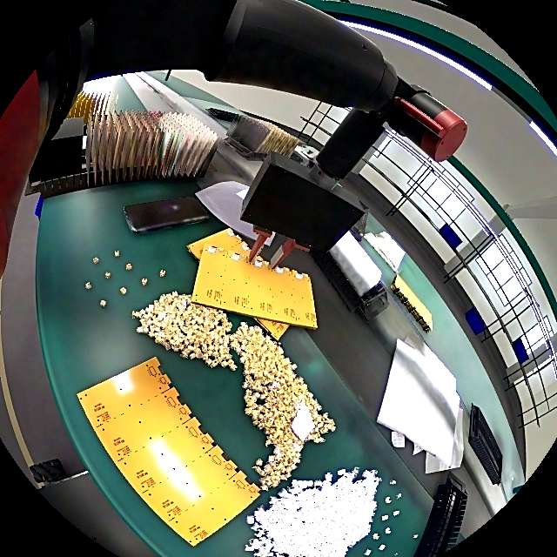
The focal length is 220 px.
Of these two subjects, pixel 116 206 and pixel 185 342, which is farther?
pixel 116 206

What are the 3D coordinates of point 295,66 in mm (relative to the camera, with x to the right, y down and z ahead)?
(8, -98, 69)

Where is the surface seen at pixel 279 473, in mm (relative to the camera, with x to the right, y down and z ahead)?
(2, 231, 189)

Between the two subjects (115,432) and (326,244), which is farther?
(326,244)

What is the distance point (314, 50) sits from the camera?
61 mm

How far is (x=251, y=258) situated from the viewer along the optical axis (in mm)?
350

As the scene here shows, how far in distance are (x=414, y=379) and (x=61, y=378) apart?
2.093 feet

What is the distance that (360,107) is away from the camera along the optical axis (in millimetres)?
116

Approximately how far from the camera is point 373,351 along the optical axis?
1.395 feet

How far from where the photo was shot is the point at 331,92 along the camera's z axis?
0.092 metres

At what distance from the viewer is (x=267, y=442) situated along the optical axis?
21.3cm

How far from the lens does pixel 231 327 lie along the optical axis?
0.973ft

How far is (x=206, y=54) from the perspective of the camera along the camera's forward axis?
6.1 centimetres

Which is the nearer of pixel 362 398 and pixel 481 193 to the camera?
pixel 362 398

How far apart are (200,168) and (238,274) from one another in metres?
0.322

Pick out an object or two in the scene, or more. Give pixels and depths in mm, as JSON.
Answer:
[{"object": "large white bag", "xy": [426, 419], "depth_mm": 353}, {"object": "small beige connectors", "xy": [265, 372], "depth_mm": 269}, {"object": "rack", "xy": [477, 429], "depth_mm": 371}, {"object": "yellow circuit board", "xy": [204, 478], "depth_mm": 155}, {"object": "black phone", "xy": [173, 216], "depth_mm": 366}]

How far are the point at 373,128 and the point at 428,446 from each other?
58.2 cm

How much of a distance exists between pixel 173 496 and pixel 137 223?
15.29 inches
